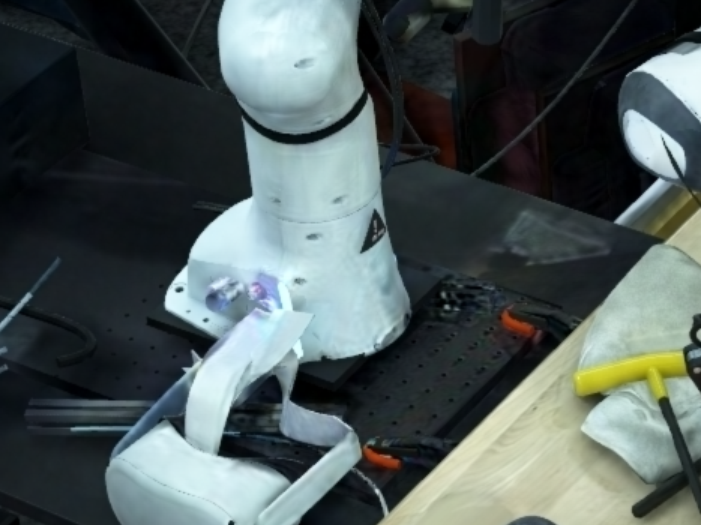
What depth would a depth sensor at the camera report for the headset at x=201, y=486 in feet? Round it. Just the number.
9
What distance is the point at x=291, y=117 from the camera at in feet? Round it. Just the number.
9
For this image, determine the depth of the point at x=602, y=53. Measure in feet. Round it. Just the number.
14
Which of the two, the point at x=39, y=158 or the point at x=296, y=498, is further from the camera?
point at x=39, y=158
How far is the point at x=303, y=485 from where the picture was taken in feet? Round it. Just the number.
9
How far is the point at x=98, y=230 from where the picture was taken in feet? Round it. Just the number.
11
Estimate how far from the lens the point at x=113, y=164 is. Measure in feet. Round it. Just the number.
11
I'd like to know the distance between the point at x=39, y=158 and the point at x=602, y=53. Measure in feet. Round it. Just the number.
4
